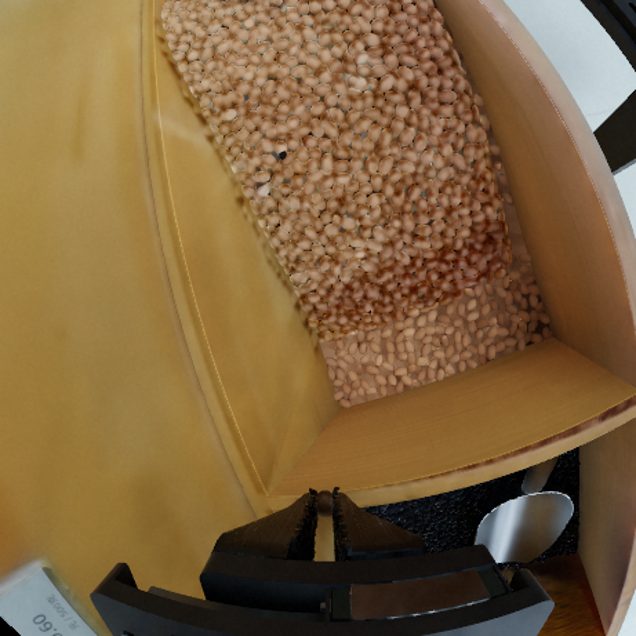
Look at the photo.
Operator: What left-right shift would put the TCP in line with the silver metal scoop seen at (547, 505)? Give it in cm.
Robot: Best guess: 23.1 cm right.
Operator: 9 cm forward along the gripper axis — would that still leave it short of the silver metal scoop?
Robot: Yes
